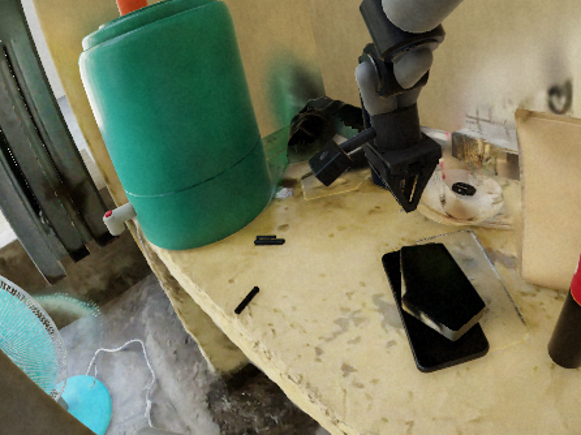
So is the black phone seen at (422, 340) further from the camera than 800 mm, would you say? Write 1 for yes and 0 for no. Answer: 0
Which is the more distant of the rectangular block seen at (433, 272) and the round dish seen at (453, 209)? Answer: round dish
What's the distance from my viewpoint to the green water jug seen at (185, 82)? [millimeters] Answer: 466
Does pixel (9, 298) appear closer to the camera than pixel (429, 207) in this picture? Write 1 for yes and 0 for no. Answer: 0
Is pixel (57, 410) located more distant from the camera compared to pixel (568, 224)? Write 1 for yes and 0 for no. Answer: 0
